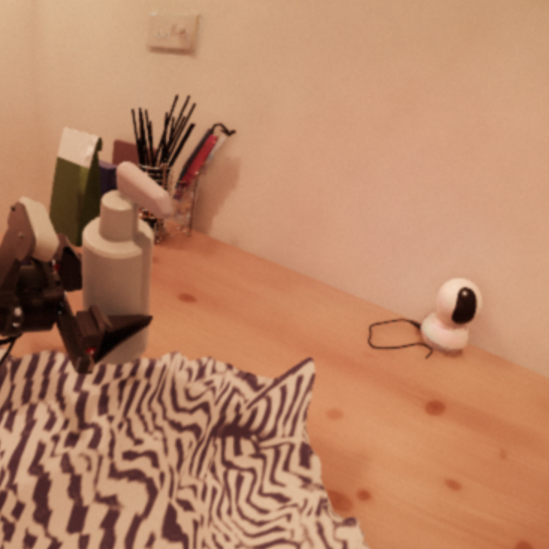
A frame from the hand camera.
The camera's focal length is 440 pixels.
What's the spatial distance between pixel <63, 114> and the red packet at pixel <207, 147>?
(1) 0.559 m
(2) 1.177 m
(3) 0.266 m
(1)
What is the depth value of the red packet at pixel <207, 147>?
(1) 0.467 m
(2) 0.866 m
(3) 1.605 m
(2)
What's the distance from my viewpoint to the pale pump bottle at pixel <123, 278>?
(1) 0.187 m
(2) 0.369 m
(2)
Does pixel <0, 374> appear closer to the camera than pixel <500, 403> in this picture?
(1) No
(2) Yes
(2)
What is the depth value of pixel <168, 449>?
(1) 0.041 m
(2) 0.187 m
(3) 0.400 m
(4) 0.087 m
(3)
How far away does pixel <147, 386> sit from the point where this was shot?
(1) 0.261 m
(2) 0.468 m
(2)
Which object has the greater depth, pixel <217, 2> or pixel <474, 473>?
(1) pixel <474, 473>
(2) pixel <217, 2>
(2)
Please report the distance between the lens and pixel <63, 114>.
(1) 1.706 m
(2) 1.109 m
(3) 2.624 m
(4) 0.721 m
(2)
